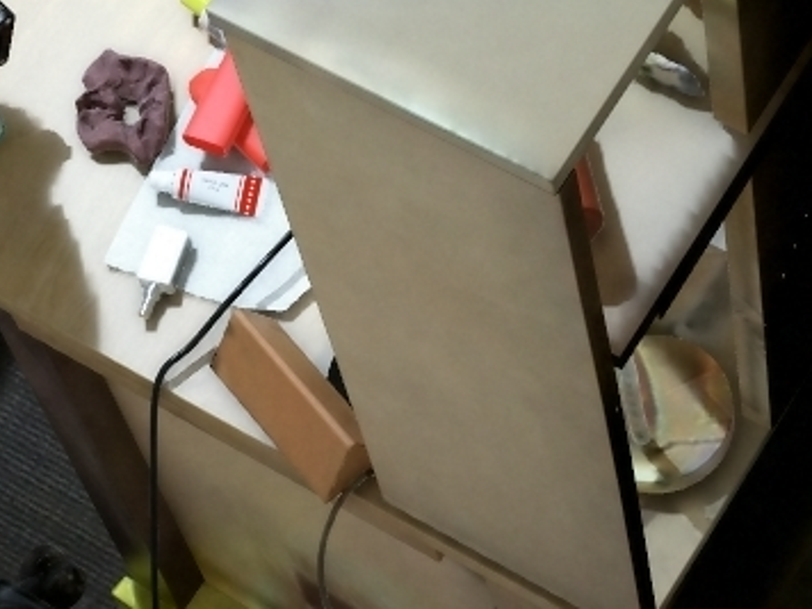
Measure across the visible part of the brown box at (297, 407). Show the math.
Physical span ~ 16.2 cm
Edges: (228, 325), (355, 477)
Apparent span = sqrt((355 - 228)**2 + (477 - 325)**2) = 198 px
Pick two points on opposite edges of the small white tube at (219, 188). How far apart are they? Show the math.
Physical span ~ 8.0 cm
Edges: (173, 179), (266, 198)
Apparent span = sqrt((266 - 173)**2 + (198 - 179)**2) = 95 px
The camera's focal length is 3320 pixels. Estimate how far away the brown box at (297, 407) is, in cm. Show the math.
Depth = focal length * physical span / apparent span = 3320 * 16.2 / 198 = 271.6 cm
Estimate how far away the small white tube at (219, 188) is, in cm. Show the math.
Depth = focal length * physical span / apparent span = 3320 * 8.0 / 95 = 279.6 cm
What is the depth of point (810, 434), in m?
2.823
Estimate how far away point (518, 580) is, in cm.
259.9
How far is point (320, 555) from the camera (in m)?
2.683
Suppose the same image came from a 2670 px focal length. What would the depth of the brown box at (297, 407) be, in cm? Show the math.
Depth = focal length * physical span / apparent span = 2670 * 16.2 / 198 = 218.5 cm
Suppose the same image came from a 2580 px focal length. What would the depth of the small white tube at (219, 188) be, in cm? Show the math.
Depth = focal length * physical span / apparent span = 2580 * 8.0 / 95 = 217.3 cm
